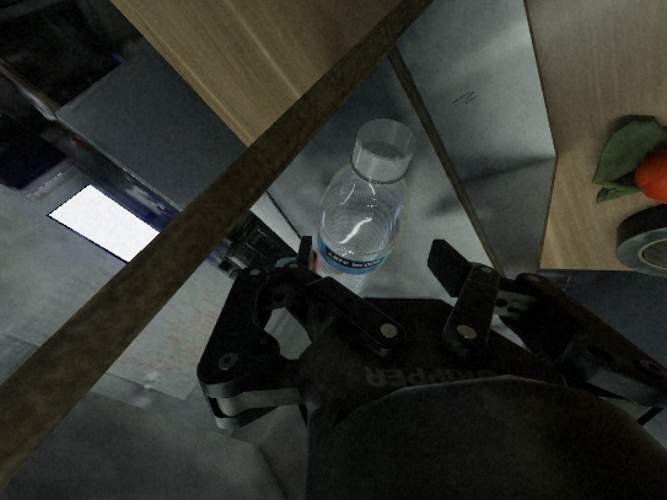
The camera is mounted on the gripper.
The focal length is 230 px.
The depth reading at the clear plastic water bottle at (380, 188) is 127 millimeters.
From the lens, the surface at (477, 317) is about 83 millimeters away.
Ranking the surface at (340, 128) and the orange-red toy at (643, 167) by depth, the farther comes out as the orange-red toy at (643, 167).
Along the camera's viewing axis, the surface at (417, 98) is 131 millimeters out.
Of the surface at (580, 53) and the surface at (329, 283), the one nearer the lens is the surface at (329, 283).
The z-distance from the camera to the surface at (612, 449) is 34 millimeters.
